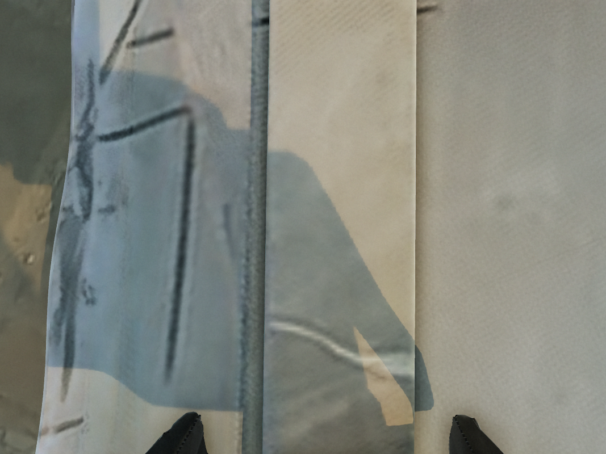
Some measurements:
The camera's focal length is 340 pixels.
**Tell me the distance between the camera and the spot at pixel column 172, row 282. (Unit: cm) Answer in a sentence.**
The distance between the lens and the spot at pixel column 172, row 282 is 10.5 centimetres.

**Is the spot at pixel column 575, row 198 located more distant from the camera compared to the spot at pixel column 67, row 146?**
no

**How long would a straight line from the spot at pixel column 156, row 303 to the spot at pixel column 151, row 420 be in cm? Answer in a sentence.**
A straight line from the spot at pixel column 156, row 303 to the spot at pixel column 151, row 420 would be 3.4 centimetres long.

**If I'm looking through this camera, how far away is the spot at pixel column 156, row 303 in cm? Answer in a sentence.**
The estimated depth of the spot at pixel column 156, row 303 from the camera is 10.6 centimetres.

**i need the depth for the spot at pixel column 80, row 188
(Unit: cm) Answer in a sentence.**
Relative to the camera, the spot at pixel column 80, row 188 sits at a depth of 11.6 centimetres.

